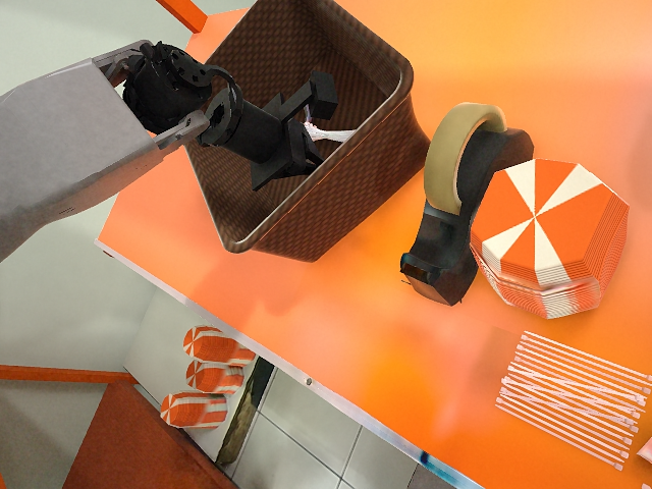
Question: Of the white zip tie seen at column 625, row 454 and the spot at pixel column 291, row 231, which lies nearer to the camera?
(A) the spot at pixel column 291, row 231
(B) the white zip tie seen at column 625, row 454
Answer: B

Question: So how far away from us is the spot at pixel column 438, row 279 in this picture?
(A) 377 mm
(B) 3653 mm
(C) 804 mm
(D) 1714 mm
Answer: A

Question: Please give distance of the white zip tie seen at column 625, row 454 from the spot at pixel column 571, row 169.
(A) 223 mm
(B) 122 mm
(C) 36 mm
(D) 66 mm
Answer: A

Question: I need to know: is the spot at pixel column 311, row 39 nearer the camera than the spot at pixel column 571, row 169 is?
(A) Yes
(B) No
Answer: B

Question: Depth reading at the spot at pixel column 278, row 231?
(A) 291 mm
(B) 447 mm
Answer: B

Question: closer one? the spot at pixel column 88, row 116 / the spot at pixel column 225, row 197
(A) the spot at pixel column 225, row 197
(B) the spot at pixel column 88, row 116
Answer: B

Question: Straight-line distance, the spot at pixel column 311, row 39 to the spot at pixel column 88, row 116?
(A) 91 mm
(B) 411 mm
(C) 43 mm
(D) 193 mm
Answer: B

